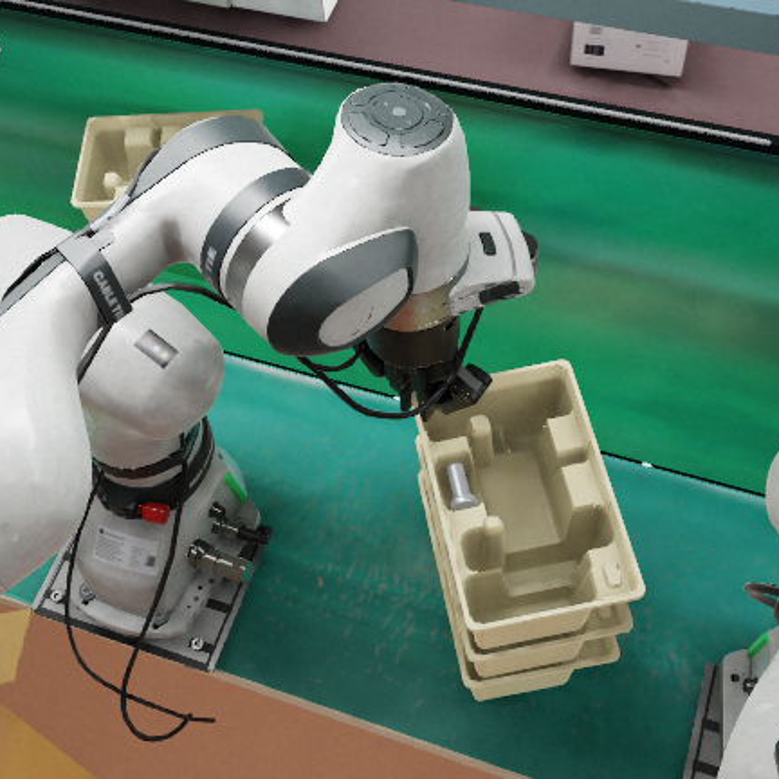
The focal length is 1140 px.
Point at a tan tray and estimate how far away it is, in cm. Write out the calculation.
Location: (540, 538)
Edges: (443, 531), (607, 477)
Apparent size = √((607 − 443)² + (531 − 477)²) = 173 px
Actual size ≈ 14.1 cm
Distance from the camera = focal length × actual size ÷ apparent size = 1140 × 14.1 ÷ 173 = 92.9 cm
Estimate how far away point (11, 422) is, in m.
0.64
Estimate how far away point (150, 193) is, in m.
0.74
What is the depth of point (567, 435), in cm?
96.7
